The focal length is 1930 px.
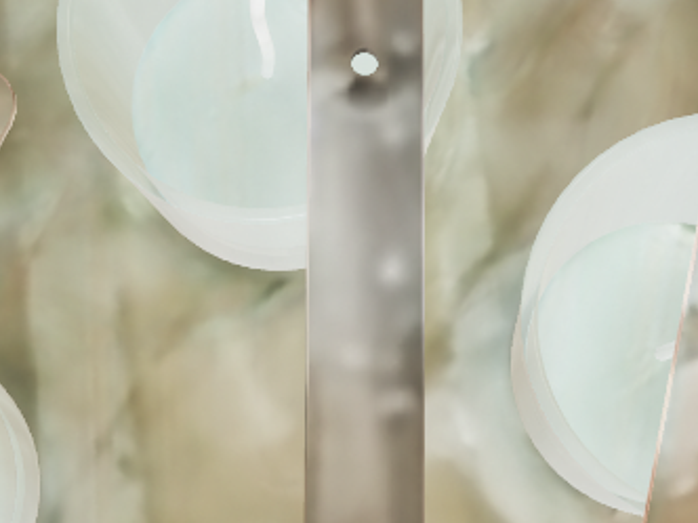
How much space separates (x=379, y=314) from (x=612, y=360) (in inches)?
5.56

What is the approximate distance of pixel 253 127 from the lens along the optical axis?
12.32 inches

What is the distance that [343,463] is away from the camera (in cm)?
17.4

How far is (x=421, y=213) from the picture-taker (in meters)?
0.177

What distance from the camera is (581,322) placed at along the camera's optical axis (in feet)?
1.021

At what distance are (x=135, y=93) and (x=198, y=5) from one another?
0.059 ft

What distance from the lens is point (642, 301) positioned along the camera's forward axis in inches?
12.28

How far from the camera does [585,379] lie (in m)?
0.310

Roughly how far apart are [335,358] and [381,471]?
11 millimetres

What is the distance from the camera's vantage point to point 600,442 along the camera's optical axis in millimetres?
308

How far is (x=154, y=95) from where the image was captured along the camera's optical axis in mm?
313

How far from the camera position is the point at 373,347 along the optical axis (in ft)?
0.575

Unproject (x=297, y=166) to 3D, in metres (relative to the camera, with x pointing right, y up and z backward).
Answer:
(-0.008, 0.015, -0.312)

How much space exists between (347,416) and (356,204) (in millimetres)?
19

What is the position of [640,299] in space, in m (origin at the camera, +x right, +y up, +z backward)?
(0.047, -0.006, -0.312)

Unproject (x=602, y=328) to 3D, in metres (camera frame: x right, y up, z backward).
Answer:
(0.041, -0.011, -0.311)
